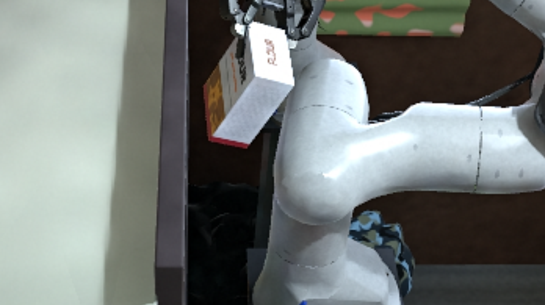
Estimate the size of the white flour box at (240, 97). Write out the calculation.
Real size ≈ 15.9 cm
Opposite edges: (212, 140), (285, 31)
Apparent size = √((285 - 212)² + (140 - 31)²) = 131 px
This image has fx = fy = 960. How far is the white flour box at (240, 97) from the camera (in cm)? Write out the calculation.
Distance from the camera = focal length · real size / apparent size = 960 · 15.9 / 131 = 116.5 cm
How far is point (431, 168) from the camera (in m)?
1.170
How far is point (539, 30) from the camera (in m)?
1.179
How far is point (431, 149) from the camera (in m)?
1.164
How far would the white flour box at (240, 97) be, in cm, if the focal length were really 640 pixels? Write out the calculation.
Distance from the camera = focal length · real size / apparent size = 640 · 15.9 / 131 = 77.7 cm
